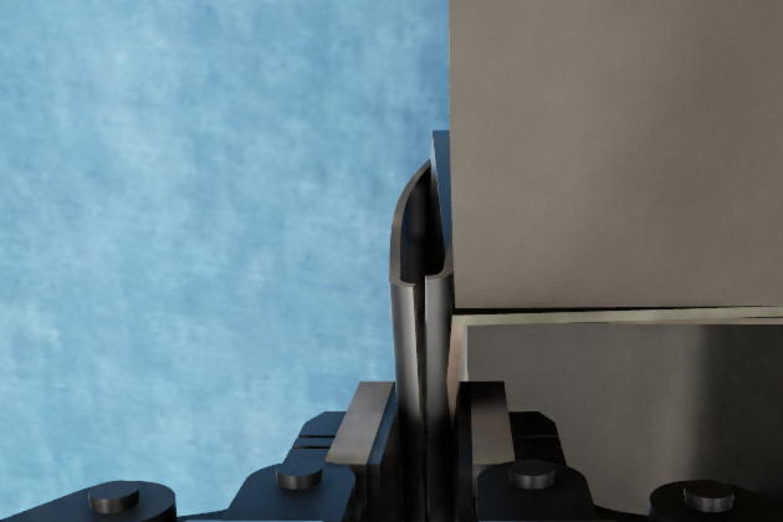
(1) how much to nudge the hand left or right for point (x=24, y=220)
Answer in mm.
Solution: 97mm left
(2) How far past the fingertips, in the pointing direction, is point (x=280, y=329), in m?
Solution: 0.09m
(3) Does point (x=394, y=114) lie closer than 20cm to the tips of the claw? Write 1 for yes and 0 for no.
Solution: 1
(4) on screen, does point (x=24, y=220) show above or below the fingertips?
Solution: Above
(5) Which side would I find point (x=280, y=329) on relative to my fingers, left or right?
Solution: Left
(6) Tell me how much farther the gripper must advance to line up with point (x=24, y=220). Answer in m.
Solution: 0.09m
